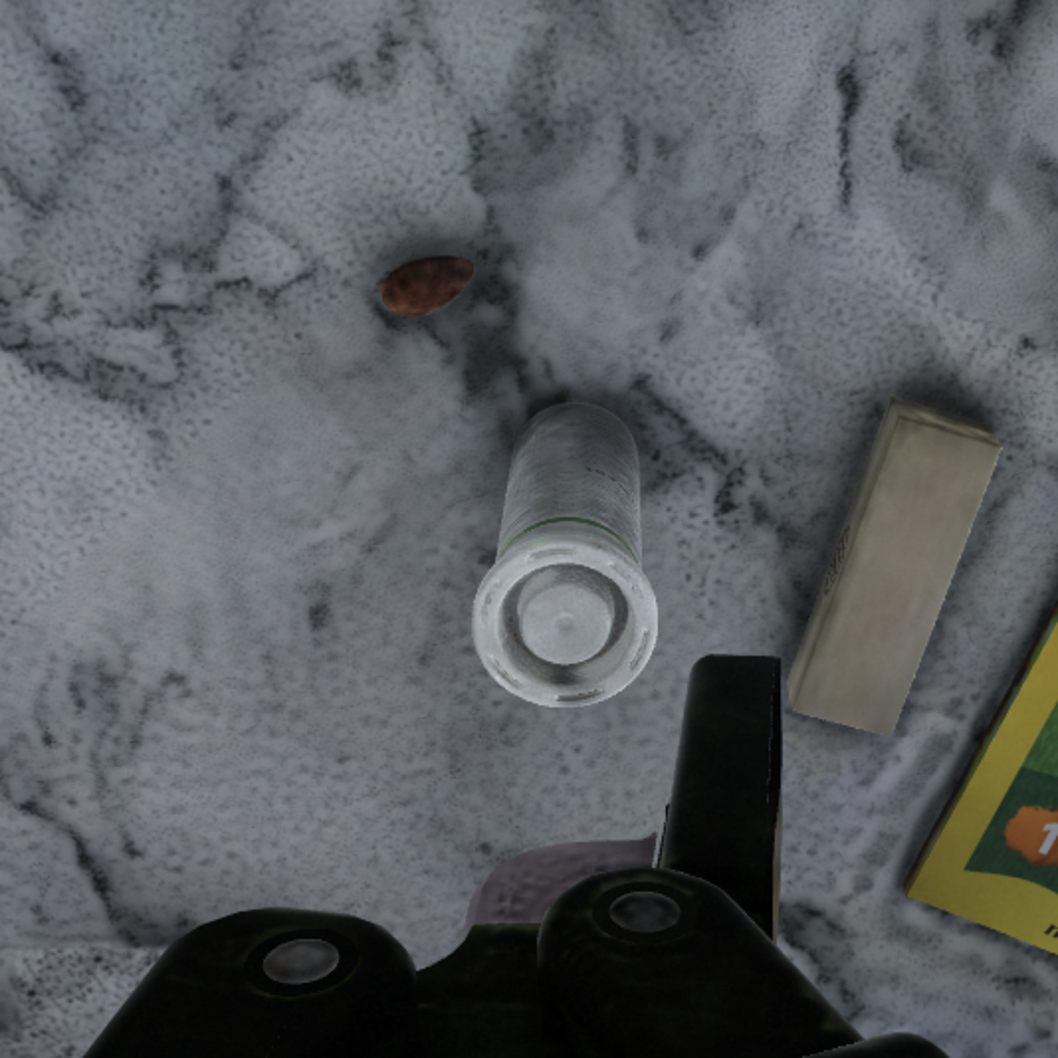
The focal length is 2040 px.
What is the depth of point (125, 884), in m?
0.482
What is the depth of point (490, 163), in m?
0.435
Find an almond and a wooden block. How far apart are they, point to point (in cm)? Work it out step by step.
Almond: at (444, 276), depth ≈ 43.5 cm
Wooden block: at (922, 446), depth ≈ 44.8 cm
Gap across the image ≈ 10.9 cm
Depth gap = 44.8 - 43.5 = 1.3 cm
Straight-line distance = sqrt(gap across the image^2 + depth gap^2) = sqrt(10.9^2 + 1.3^2) = 11.0 cm
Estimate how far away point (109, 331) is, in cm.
43.9
